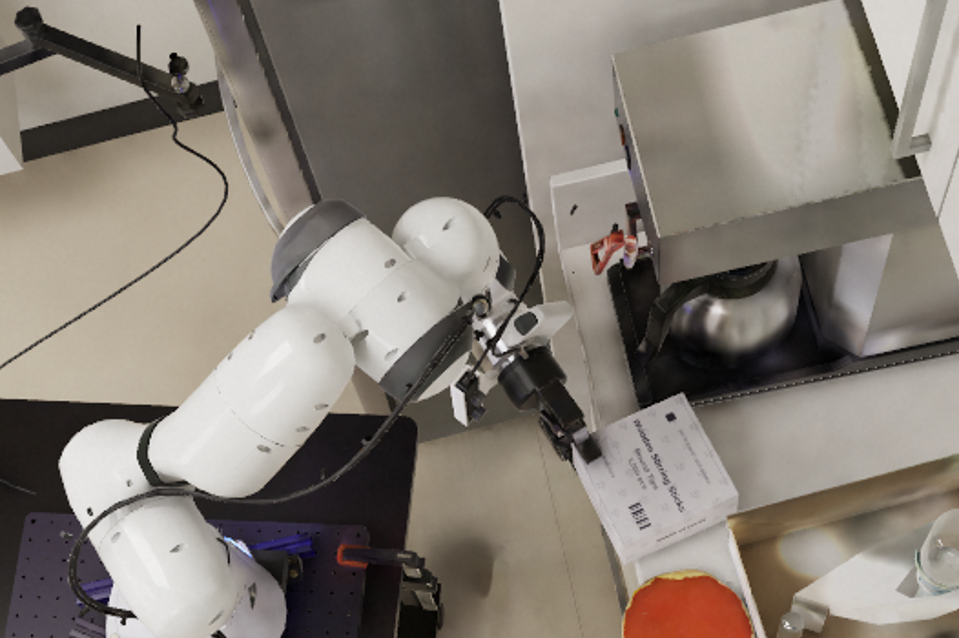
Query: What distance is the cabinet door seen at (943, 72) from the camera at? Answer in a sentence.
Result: The cabinet door seen at (943, 72) sits about 132 cm away.
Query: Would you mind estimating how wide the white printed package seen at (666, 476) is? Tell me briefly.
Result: Something like 16 cm.
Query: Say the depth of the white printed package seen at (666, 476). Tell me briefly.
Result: About 182 cm from the camera.
